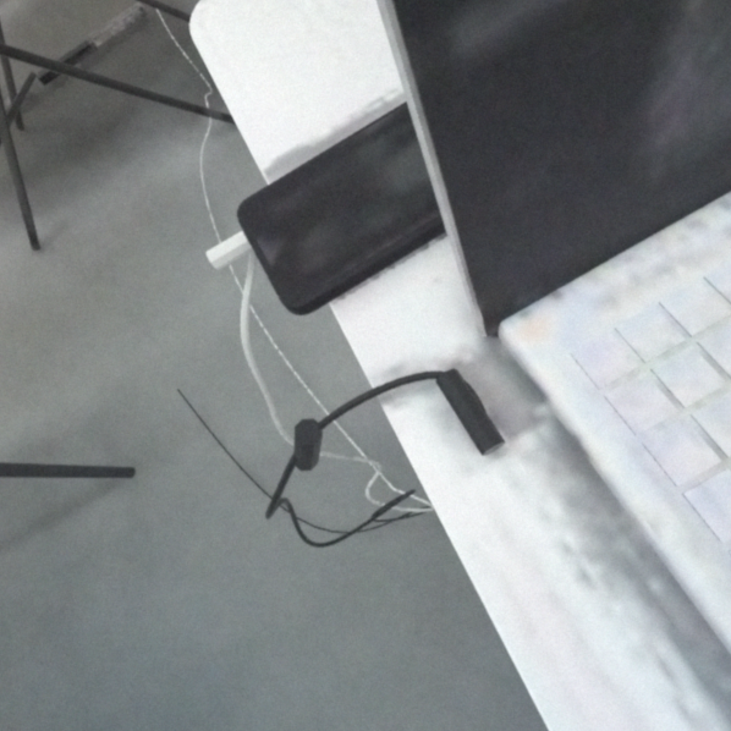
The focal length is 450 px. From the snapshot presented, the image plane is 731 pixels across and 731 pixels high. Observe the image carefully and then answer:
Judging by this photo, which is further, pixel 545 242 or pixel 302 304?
pixel 302 304

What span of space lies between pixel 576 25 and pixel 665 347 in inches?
3.99

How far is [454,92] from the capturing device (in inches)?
4.12

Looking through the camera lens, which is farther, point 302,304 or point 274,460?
point 274,460

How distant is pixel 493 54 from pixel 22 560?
4.189ft

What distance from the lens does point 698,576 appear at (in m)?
0.128

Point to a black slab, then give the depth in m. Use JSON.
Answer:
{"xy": [333, 232], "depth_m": 0.201}

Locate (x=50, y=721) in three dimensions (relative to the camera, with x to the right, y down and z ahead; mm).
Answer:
(-591, 669, 864)

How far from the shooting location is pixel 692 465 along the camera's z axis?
5.38 inches

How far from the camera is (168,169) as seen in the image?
1.309m

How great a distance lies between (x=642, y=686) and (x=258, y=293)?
3.435 ft

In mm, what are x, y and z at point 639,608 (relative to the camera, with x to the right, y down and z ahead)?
(84, 75, 139)

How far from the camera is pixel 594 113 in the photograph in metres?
0.122

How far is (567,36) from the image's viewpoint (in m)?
0.105

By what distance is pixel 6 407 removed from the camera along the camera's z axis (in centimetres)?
114.4

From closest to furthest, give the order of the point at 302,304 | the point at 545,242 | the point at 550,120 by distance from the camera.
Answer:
the point at 550,120, the point at 545,242, the point at 302,304

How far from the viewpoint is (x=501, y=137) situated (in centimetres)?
11.7

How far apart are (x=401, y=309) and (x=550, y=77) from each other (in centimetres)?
9.9
